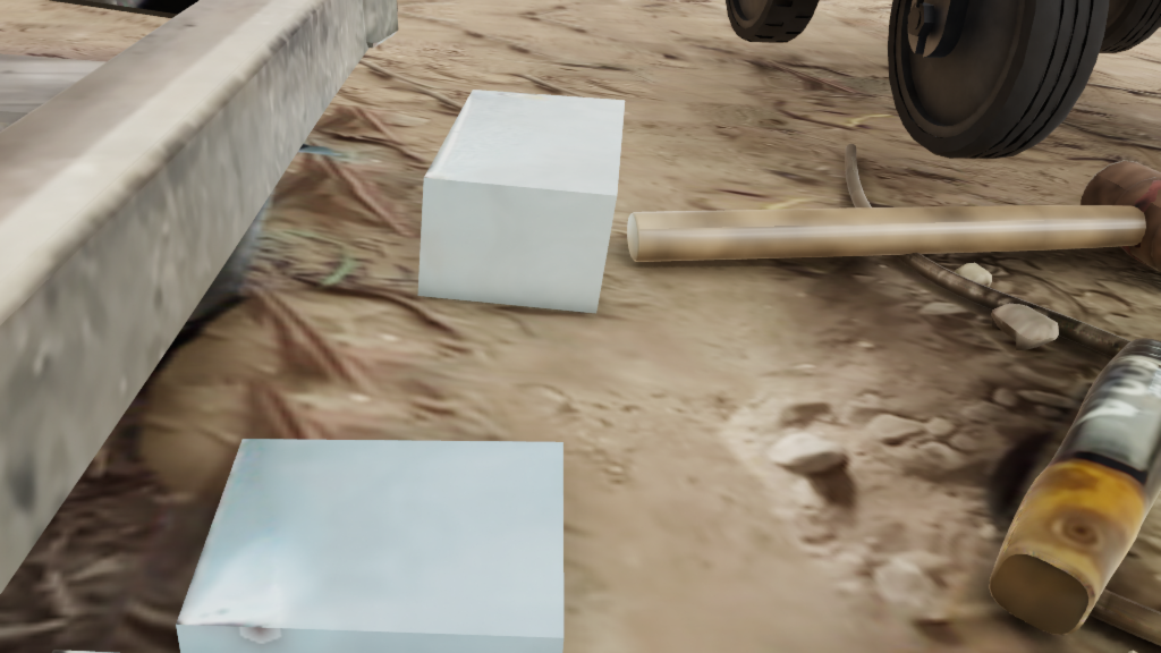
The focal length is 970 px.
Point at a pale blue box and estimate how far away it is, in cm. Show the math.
Position in the image: (491, 202)
Edges: (422, 191), (615, 207)
Size in pixels = √((615 - 422)² + (207 - 191)²) = 194 px
True size ≈ 8.1 cm
Depth = focal length × true size / size in pixels = 970 × 8.1 / 194 = 40.5 cm
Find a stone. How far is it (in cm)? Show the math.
Position in the image: (1023, 320)
Edges: (992, 312), (1048, 342)
Size in pixels = √((1048 - 992)² + (342 - 312)²) = 64 px
True size ≈ 2.9 cm
Depth = focal length × true size / size in pixels = 970 × 2.9 / 64 = 44.0 cm
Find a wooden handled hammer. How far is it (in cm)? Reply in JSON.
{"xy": [1106, 220], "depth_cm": 50.7}
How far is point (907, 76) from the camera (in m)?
0.653
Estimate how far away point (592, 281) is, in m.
0.421
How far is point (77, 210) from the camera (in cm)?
18.5
